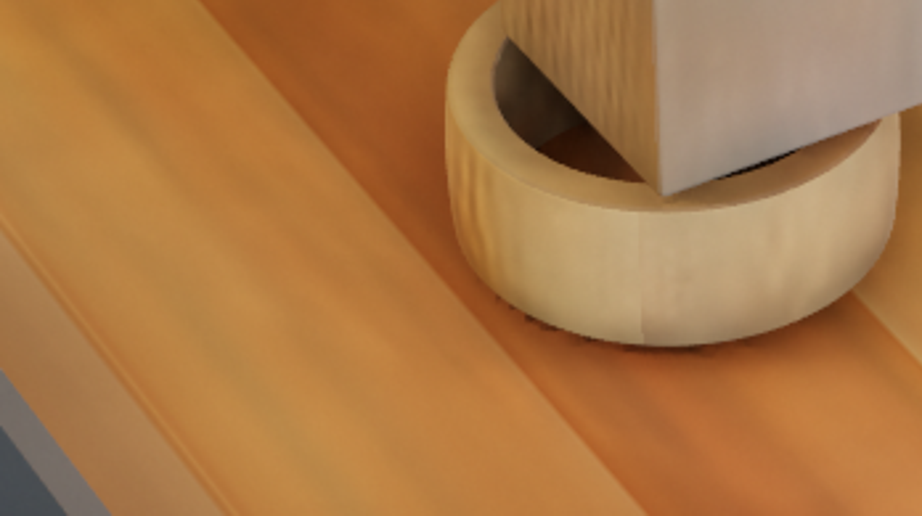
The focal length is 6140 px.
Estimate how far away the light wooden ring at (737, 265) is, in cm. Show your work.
True size ~ 3.9 cm
Opposite edges: (445, 140), (873, 263)
Apparent size = sqrt((873 - 445)**2 + (263 - 140)**2) = 445 px
Depth = focal length * true size / apparent size = 6140 * 3.9 / 445 = 53.8 cm
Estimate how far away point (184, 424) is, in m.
0.53
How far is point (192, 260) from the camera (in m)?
0.55
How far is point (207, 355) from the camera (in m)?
0.54
